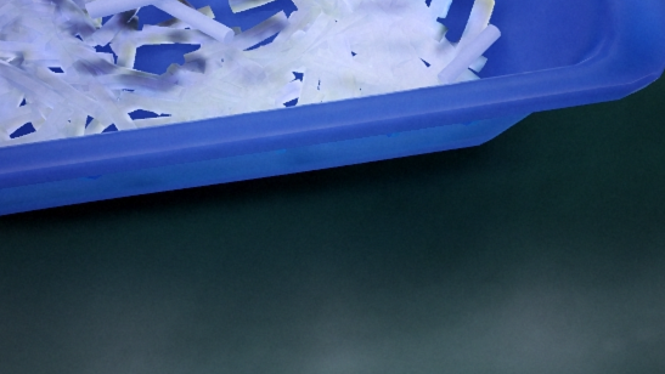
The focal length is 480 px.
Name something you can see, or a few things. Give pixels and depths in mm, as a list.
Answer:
- thin white rod [108,7]: 140 mm

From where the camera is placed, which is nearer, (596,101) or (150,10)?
(596,101)

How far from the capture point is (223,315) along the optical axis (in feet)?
0.462

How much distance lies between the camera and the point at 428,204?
0.145 m

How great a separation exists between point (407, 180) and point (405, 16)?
1.88 inches

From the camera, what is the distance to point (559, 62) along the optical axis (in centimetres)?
11.0

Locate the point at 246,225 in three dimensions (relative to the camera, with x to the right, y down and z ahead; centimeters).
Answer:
(-2.6, 1.2, 14.7)

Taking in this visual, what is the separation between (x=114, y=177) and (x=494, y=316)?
0.110 m

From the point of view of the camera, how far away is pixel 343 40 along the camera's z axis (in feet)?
0.430

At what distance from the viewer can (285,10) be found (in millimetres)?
159

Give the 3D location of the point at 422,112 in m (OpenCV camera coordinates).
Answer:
(0.017, -0.014, 0.088)

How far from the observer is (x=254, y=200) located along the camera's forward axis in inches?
5.84

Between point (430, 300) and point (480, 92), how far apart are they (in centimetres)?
7.1

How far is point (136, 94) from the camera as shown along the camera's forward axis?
0.139 m

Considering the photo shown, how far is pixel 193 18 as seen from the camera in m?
0.141

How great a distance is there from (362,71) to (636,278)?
10.0 cm

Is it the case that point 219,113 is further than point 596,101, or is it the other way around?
point 219,113

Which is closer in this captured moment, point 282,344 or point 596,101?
point 596,101
